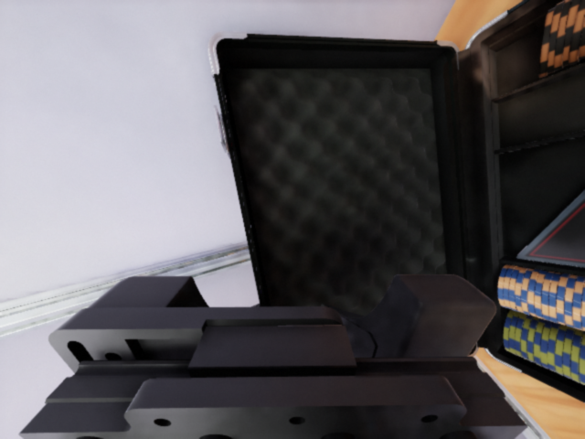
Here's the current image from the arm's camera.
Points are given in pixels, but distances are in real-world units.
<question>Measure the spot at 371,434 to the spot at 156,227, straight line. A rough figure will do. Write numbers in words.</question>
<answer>Twenty-six centimetres</answer>
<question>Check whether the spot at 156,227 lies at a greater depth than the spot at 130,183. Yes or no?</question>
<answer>Yes</answer>
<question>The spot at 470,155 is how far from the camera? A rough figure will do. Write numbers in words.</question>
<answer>Sixteen centimetres</answer>
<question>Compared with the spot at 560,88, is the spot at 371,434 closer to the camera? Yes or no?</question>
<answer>Yes</answer>
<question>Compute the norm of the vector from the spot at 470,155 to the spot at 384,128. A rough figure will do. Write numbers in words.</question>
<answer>Eight centimetres</answer>
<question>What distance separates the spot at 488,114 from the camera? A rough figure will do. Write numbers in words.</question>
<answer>Sixteen centimetres</answer>
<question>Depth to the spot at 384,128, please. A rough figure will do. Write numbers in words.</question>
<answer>Seventeen centimetres</answer>
